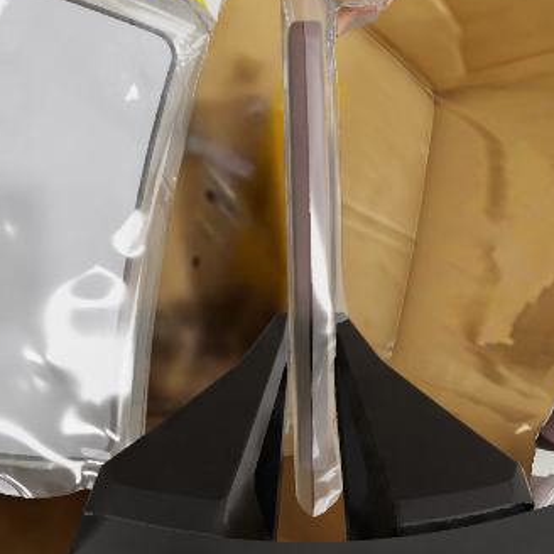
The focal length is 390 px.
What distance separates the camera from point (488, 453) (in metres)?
0.046

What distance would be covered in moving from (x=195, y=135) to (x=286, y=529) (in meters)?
0.178

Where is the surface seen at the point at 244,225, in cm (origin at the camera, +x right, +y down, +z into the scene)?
(-1.6, -2.5, 18.9)

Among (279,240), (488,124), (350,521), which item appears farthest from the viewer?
(488,124)

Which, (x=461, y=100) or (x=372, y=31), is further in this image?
(x=461, y=100)

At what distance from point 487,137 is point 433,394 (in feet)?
0.625

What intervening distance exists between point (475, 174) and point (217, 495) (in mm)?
275

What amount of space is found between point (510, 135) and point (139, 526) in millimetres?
301

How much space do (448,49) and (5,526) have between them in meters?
0.348

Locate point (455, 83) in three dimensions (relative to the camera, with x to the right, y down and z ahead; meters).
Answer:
(0.143, -0.151, 0.261)

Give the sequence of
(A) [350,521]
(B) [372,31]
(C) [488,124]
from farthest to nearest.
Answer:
(C) [488,124], (B) [372,31], (A) [350,521]

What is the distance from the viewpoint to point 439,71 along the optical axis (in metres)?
0.252

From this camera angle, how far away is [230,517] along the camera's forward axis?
0.044m

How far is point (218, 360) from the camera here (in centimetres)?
18.7

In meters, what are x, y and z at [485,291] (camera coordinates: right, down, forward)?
(0.137, 0.013, 0.233)

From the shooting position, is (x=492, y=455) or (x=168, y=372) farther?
(x=168, y=372)

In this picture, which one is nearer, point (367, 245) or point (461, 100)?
point (367, 245)

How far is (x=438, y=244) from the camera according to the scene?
262mm

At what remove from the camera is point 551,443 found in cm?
22.5

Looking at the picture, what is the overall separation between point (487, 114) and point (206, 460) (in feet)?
0.998

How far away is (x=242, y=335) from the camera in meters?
0.194

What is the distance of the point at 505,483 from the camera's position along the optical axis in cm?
3.9

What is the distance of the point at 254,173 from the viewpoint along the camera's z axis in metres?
0.190
